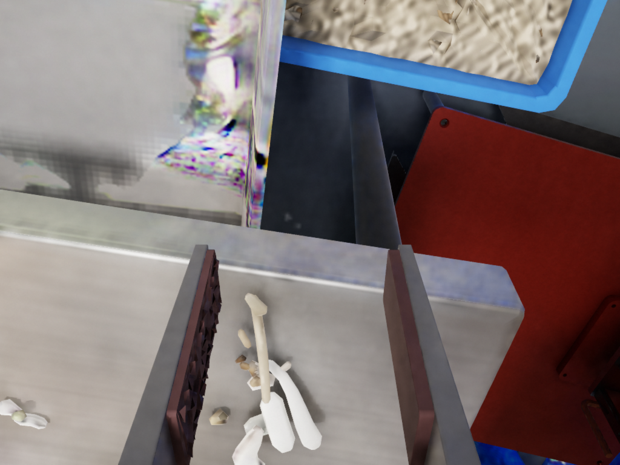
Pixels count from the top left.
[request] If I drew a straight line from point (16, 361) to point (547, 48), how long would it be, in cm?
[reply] About 69.3 centimeters, straight-line.
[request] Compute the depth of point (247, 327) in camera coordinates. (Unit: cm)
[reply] About 30.2 centimeters.
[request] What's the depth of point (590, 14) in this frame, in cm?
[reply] Close to 65.5 centimeters.
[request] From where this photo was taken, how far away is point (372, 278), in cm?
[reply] 29.0 centimeters from the camera.
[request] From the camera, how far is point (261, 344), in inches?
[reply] Somewhere near 11.1 inches.
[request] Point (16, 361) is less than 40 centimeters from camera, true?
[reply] yes
